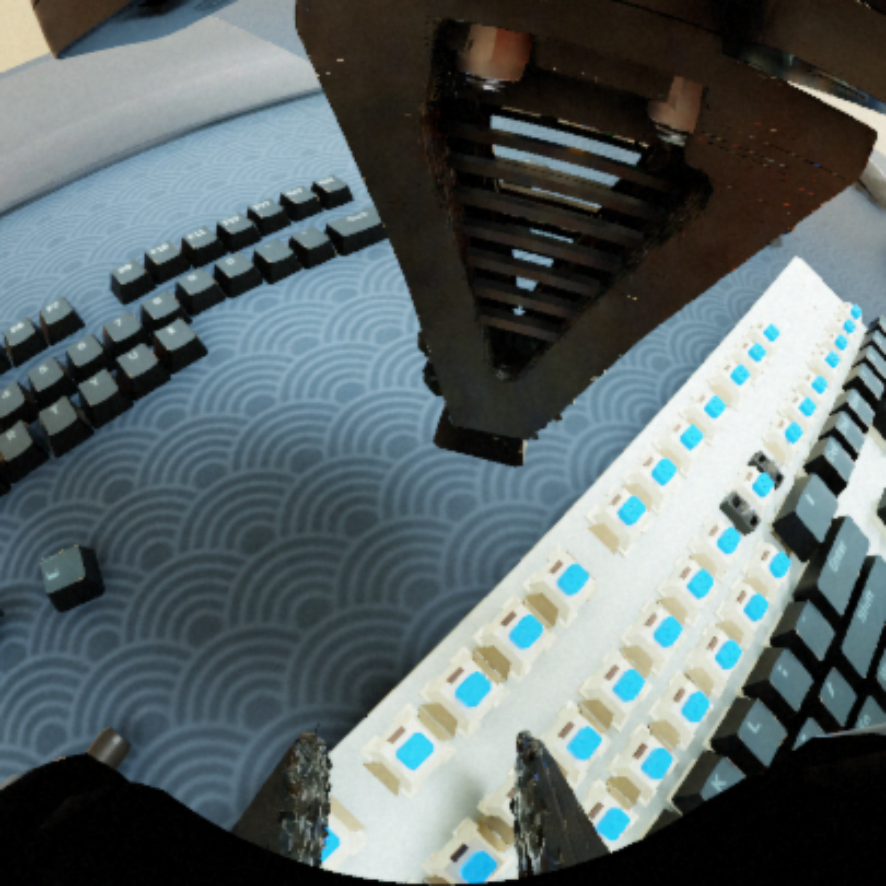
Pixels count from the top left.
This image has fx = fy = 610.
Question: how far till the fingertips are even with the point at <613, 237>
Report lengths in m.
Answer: 0.016

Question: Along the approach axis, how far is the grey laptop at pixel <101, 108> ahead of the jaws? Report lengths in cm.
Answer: 34.7

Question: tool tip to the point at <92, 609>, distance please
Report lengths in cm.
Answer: 11.9

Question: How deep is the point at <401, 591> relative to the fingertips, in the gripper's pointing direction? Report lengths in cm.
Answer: 7.3

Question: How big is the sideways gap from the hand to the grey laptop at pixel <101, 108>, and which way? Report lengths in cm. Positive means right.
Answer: -22.8

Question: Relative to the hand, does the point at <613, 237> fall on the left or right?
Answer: right

